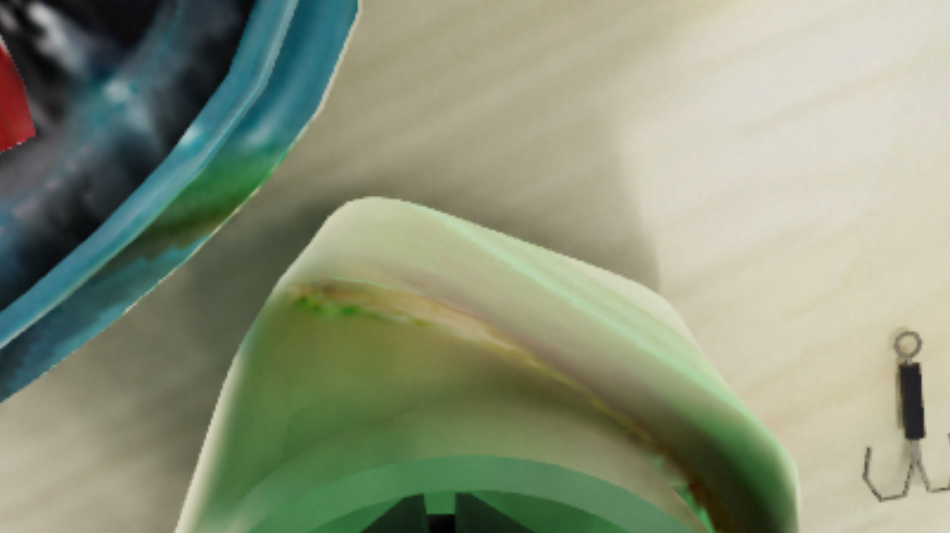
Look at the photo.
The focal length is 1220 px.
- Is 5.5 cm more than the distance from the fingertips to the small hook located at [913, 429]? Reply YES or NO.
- NO
